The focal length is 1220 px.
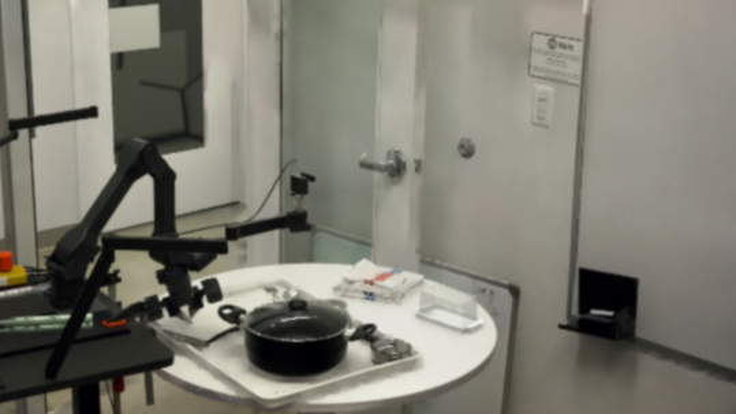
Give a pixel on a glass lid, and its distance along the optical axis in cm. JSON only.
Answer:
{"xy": [317, 325], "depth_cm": 275.7}

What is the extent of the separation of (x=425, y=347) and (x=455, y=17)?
1.222 meters

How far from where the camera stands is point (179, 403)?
13.907 ft

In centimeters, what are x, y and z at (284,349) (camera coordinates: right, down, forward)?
(-18.6, 31.6, 271.6)

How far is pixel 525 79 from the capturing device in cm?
360.3

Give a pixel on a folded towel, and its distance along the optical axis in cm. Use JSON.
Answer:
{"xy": [372, 273], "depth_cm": 332.8}

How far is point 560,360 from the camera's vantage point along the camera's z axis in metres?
3.699

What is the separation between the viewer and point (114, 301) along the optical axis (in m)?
2.831

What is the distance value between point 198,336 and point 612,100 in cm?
131.5

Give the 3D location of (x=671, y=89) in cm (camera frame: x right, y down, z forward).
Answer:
(80.7, -31.3, 324.4)

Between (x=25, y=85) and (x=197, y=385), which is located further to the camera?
(x=25, y=85)

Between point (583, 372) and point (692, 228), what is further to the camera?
point (583, 372)

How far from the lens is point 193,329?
3.023m

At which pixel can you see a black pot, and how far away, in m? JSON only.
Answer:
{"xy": [262, 358], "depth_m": 2.744}

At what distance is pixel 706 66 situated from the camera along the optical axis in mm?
3157

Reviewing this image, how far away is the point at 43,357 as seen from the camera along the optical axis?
2.469 metres

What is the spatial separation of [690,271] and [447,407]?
1.066m

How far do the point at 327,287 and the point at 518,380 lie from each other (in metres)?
0.832

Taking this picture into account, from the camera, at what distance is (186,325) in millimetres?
3045

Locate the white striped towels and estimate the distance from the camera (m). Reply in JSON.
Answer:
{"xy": [340, 291], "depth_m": 3.293}
